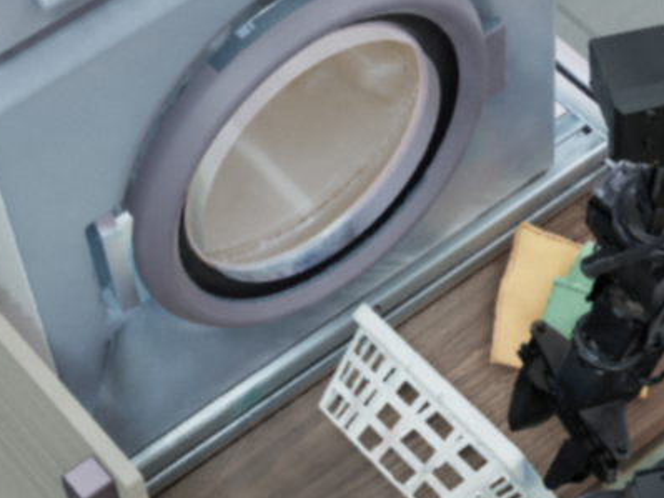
Looking at this photo, what's the depth of the washing machine door at <315, 72>? In feet, please. No need to be exact. Format: JSON
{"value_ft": 4}
Looking at this photo, what's the depth of the surface at <526, 257>? In feet, please. No need to be exact. Format: JSON
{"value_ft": 5}
Looking at this photo, what's the depth of the surface at <17, 24>? In feet, please. No need to be exact. Format: JSON
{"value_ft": 4}
Looking at this photo, what's the depth of the surface at <268, 307>? In feet, please. No need to be exact. Format: JSON
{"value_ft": 4}
Looking at this photo, what's the depth of the surface at <180, 174>? In feet, please. No need to be exact. Format: JSON
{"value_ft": 4}
Looking at this photo, what's the depth of the surface at <486, 4>? In feet, please. No need to be exact. Format: JSON
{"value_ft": 4}
1.9 feet: is the surface at <495, 407> farther than that from the camera? Format: JSON
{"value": true}
